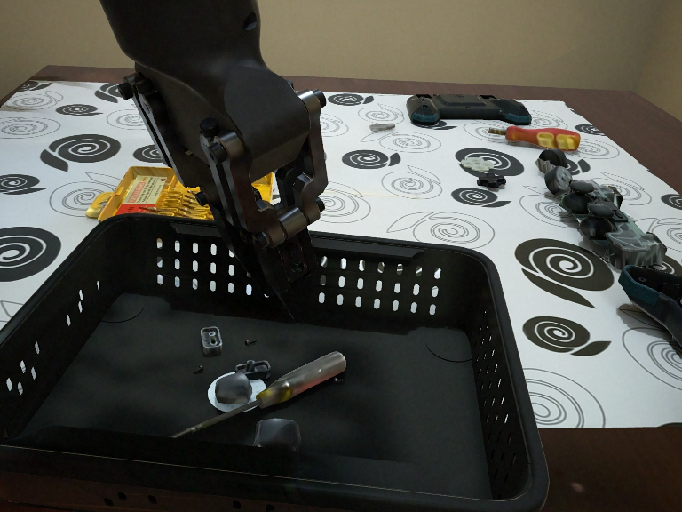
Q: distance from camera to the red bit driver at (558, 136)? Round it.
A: 69cm
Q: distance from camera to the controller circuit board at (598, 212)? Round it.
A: 49cm
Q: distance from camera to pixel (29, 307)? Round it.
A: 30cm
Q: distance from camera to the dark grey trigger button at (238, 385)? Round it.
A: 32cm
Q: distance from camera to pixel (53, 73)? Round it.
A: 84cm
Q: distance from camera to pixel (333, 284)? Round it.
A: 39cm
